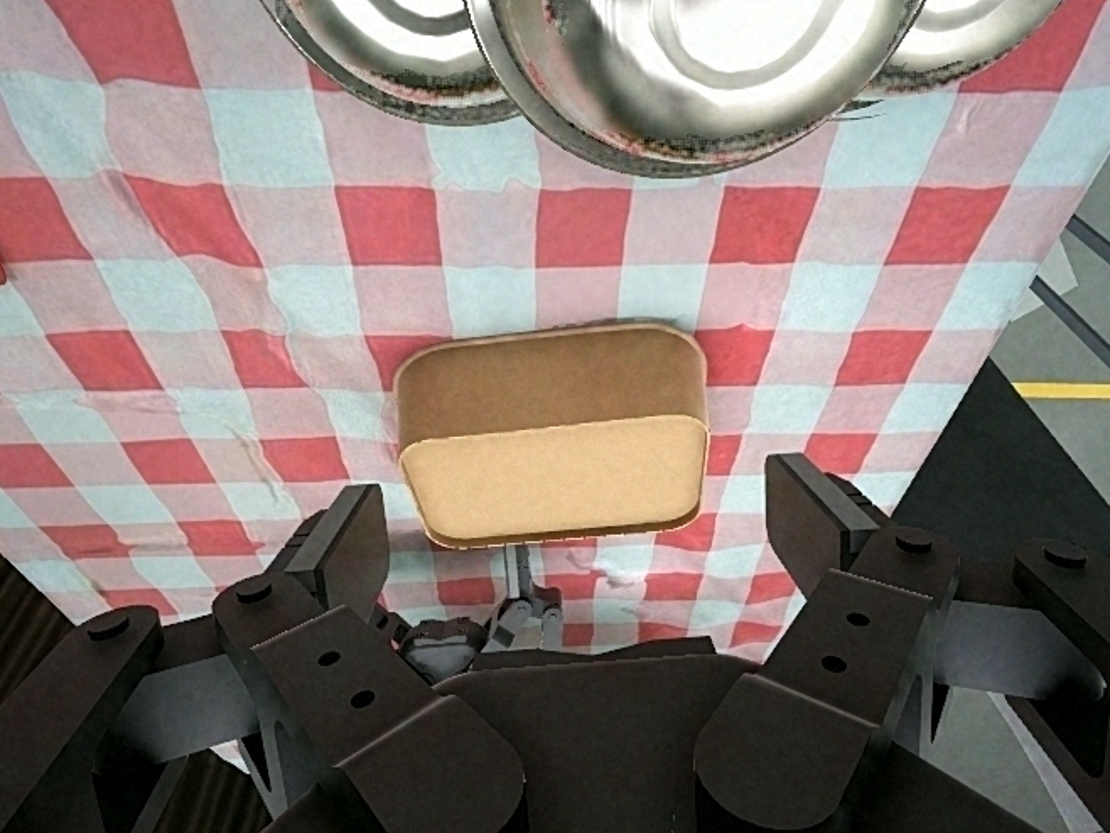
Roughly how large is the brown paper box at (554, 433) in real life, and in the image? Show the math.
Physical span ≈ 14.0 cm
Endpoints: (398, 447), (708, 421)
Span in the image = √((708 - 398)² + (447 - 421)²) = 311 px
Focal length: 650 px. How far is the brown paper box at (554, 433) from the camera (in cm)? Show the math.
Distance = focal length × physical span / span in the image = 650 × 14.0 / 311 = 29.3 cm
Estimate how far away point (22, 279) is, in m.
0.287
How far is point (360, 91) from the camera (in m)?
0.238
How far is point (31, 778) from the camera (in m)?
0.068
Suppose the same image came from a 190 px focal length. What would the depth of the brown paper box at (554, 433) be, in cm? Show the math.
Distance = focal length × physical span / span in the image = 190 × 14.0 / 311 = 8.6 cm
